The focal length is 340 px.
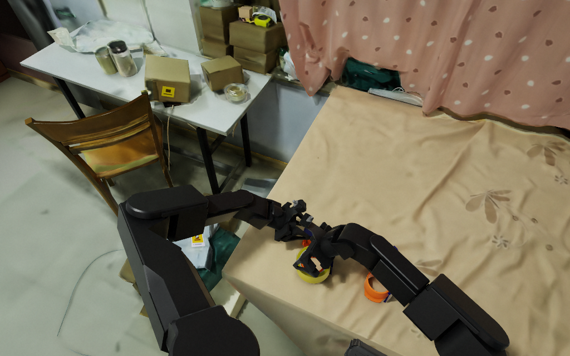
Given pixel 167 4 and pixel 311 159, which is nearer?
pixel 311 159

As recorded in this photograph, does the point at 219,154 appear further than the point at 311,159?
Yes

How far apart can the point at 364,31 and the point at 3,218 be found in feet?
7.27

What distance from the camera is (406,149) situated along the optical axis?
127.6 centimetres

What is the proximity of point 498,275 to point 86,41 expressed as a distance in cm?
208.4

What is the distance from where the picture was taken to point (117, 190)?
2130 millimetres

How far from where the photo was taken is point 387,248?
77.1 centimetres

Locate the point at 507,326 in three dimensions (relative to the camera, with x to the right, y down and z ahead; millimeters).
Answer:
(578, 386, 890)

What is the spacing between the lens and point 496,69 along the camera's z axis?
116.7 cm

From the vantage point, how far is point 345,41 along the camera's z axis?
1.36 m

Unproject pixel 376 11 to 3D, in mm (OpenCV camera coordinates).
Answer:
(340, -618, 1273)

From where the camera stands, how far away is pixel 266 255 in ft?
3.35

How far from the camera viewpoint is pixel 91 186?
2.15 meters

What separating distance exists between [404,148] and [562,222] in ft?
1.73

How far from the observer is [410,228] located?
107.0 centimetres

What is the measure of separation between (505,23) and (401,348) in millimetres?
1004

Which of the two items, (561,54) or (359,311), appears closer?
(359,311)

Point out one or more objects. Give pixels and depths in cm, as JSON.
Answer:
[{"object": "small cardboard box", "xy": [218, 69], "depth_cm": 154.5}, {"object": "jar", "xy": [122, 54], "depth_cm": 158.4}, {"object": "wooden chair", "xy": [132, 134], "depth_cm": 143.5}]
